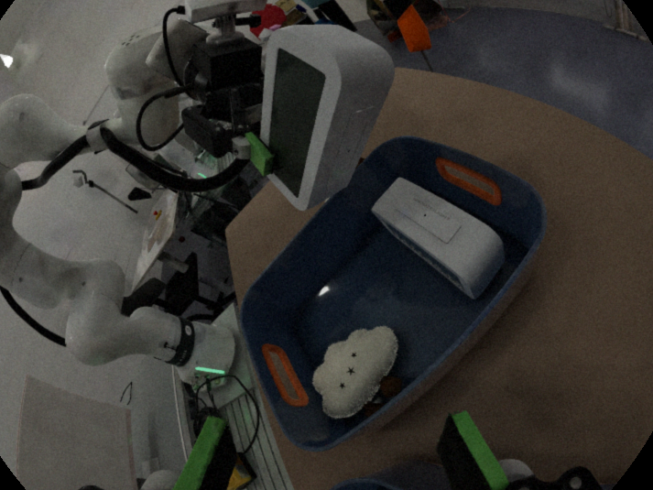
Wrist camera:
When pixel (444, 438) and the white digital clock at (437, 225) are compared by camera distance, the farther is the white digital clock at (437, 225).
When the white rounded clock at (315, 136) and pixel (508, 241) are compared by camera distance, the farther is pixel (508, 241).
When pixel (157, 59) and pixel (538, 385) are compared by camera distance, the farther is pixel (157, 59).
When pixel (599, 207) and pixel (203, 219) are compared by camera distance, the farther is pixel (203, 219).
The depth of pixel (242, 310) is 0.288 meters.
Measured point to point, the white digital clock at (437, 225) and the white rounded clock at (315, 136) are 0.126 meters apart.
